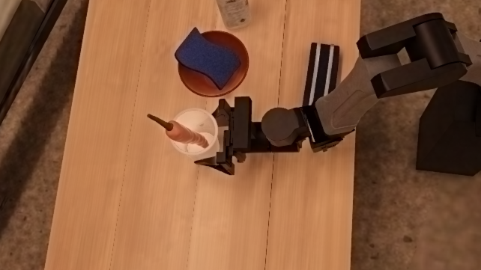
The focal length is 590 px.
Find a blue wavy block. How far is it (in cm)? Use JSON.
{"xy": [211, 64], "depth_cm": 116.9}
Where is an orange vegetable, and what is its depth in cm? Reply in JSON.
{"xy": [188, 134], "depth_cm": 105.3}
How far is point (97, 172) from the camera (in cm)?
122.1
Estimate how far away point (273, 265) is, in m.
1.101
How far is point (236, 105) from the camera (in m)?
0.989
